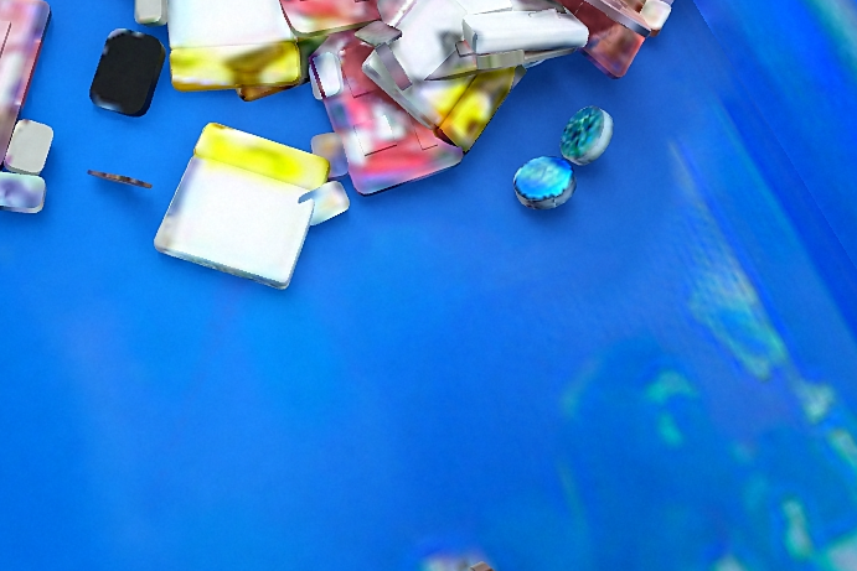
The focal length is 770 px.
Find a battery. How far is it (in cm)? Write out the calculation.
Location: (235, 218)
Endpoints: (220, 271), (264, 138)
Apparent span = √((264 - 220)² + (271 - 138)²) = 140 px
Real span ≈ 2.0 cm
Distance from the camera = focal length × real span / apparent span = 770 × 2.0 / 140 = 11.0 cm
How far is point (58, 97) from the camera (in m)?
0.111
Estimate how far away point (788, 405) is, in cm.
11.3
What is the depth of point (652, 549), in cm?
10.1
